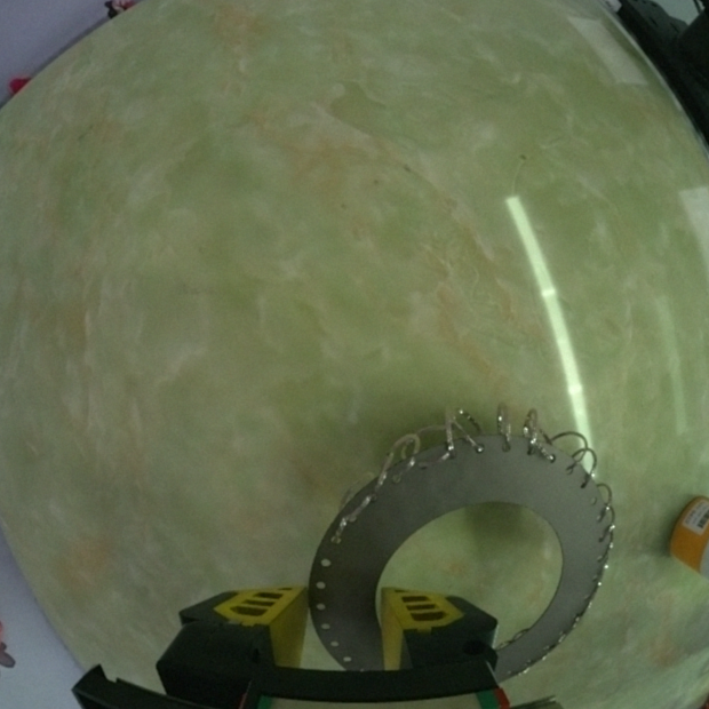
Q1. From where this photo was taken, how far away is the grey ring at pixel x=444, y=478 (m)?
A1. 0.126 metres

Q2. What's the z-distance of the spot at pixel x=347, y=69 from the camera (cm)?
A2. 17.7 centimetres

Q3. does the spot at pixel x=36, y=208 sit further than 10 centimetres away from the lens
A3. Yep

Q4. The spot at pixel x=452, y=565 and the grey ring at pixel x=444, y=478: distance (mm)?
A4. 88 millimetres

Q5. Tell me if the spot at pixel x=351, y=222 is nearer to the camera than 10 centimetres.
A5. Nope

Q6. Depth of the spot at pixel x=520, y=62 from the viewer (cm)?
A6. 17.0 centimetres

